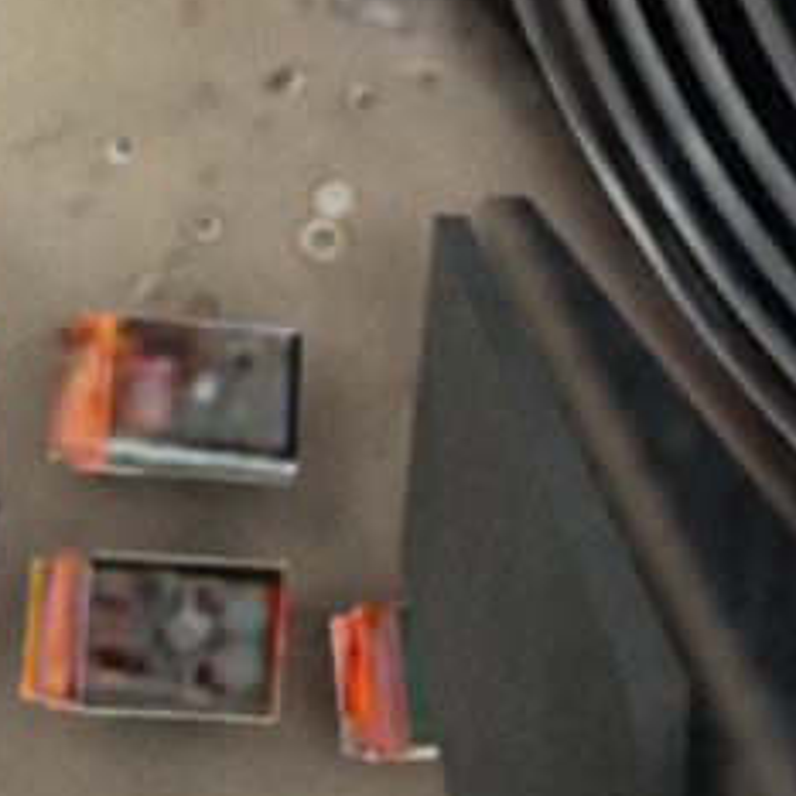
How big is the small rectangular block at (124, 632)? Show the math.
Physical size: about 1.9 cm
Opposite edges: (28, 627), (283, 642)
Size in the image = sqrt((283 - 28)^2 + (642 - 627)^2) = 255 px
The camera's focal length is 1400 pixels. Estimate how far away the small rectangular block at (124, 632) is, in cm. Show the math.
Distance from the camera = focal length * physical size / size in the image = 1400 * 1.9 / 255 = 10.4 cm
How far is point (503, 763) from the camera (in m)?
0.06
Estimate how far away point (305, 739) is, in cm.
11.1
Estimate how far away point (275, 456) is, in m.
0.11
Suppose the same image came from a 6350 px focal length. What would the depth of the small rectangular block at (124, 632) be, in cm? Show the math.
Distance from the camera = focal length * physical size / size in the image = 6350 * 1.9 / 255 = 47.3 cm
